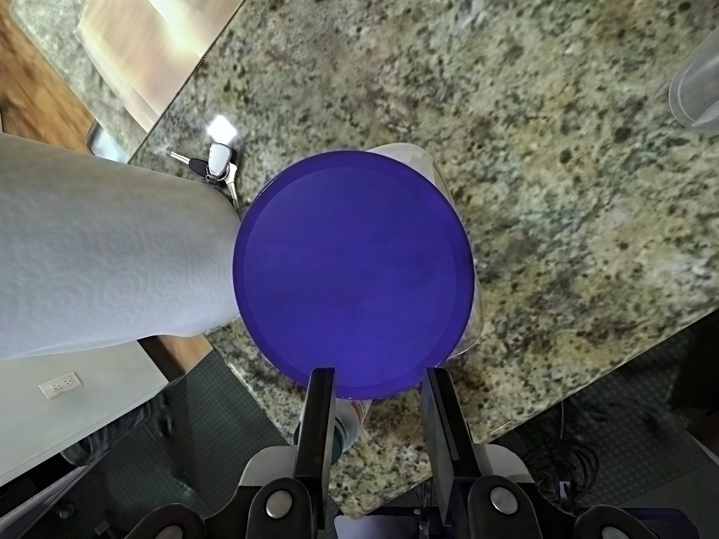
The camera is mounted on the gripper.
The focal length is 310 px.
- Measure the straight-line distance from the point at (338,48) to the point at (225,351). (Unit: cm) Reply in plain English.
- Around 34.6 cm.
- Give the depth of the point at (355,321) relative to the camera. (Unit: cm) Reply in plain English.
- Around 13.9 cm.
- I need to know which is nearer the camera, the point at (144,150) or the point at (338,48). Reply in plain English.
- The point at (338,48) sits closer.
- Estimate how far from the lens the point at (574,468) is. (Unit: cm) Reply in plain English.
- Approximately 61.2 cm.
